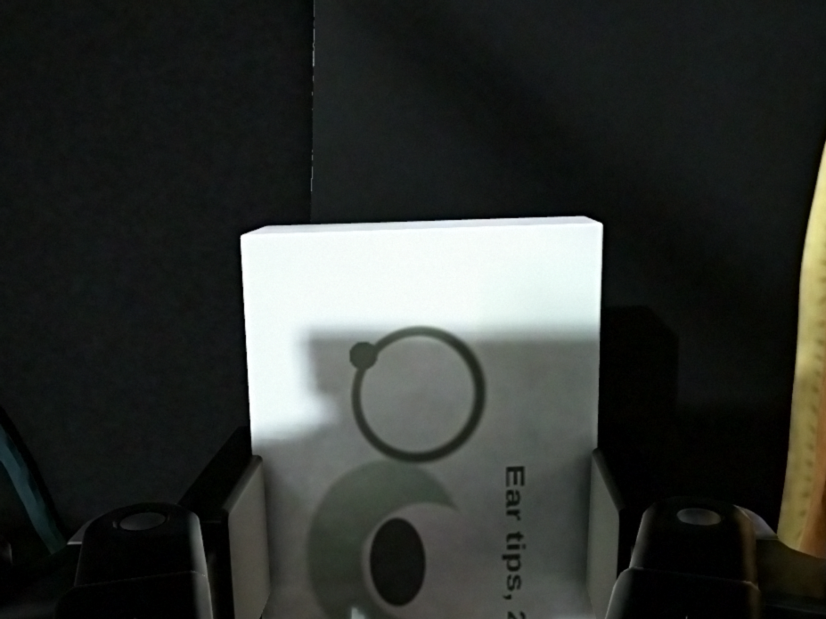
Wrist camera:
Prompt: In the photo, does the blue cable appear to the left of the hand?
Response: Yes

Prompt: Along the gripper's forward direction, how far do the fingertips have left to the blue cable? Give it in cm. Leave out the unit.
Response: 6.1

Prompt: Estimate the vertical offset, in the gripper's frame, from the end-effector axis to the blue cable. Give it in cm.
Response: 3.5 down

